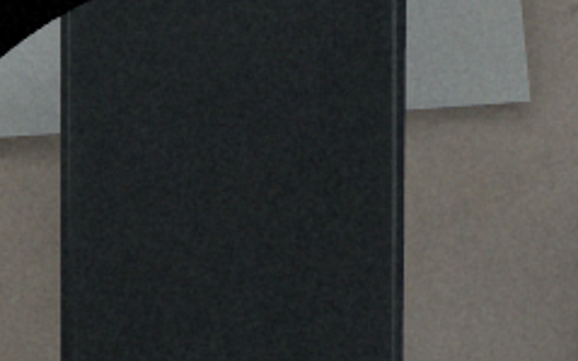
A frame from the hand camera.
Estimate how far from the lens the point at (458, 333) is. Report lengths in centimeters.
19.4 cm
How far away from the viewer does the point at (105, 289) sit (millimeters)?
93 mm
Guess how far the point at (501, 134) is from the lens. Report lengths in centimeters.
20.0 cm
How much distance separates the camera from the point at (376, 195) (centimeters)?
9.3 cm
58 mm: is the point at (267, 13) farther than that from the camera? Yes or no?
yes
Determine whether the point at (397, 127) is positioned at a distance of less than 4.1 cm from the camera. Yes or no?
no
